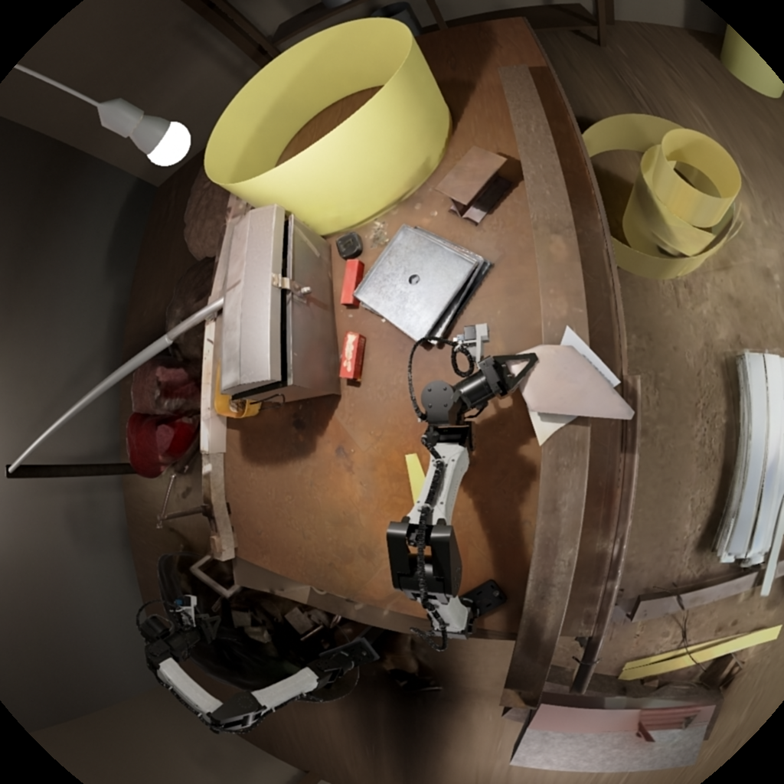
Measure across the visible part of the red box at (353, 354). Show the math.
Physical span: about 11.7 cm
Opposite edges: (350, 379), (356, 333)
Span in the image = sqrt((356 - 350)^2 + (379 - 333)^2) = 46 px
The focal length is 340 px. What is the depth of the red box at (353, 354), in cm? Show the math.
Depth = focal length * physical span / span in the image = 340 * 11.7 / 46 = 86.5 cm
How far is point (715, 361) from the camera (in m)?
1.005
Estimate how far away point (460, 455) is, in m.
0.559
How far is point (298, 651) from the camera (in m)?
1.450
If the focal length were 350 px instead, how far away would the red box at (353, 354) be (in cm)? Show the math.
Depth = focal length * physical span / span in the image = 350 * 11.7 / 46 = 89.0 cm
